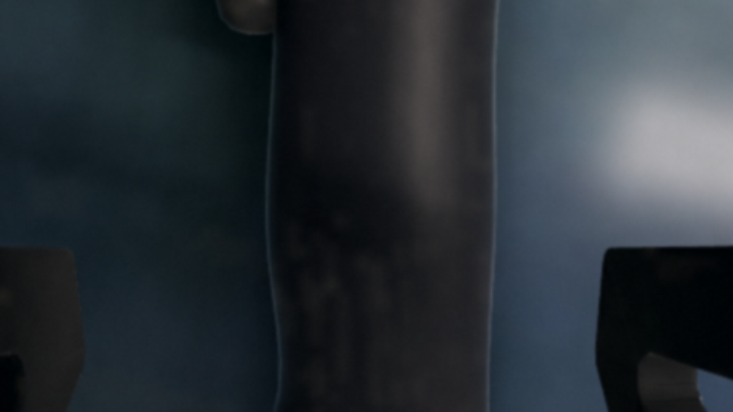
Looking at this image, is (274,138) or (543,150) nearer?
(274,138)

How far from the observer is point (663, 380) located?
0.250 ft

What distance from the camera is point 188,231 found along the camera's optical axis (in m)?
0.157

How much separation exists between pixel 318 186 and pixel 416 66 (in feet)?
0.075

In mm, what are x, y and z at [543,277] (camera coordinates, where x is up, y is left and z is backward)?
(-14, -34, -153)

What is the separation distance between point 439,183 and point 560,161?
4.4cm

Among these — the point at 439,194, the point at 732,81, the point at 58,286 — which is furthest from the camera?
the point at 732,81

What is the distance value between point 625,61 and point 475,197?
51mm

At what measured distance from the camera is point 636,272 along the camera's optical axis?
0.076m

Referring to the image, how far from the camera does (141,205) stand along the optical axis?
6.19 inches

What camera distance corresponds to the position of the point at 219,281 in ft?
0.516

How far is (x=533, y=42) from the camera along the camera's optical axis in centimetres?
15.0

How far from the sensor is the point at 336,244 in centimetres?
11.7

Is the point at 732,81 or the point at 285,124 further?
the point at 732,81

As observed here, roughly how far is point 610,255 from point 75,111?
0.113 metres

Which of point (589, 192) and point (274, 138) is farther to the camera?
point (589, 192)

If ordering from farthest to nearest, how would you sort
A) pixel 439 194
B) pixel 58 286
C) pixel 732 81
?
pixel 732 81 → pixel 439 194 → pixel 58 286

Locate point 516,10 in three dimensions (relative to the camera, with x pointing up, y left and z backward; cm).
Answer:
(3.8, -2.9, -15.0)

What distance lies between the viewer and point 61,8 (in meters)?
0.156

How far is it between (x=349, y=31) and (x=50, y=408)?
0.202 feet

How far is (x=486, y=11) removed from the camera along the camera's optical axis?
11.7 cm

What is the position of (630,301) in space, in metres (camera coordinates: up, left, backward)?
(-0.010, -0.026, -0.078)
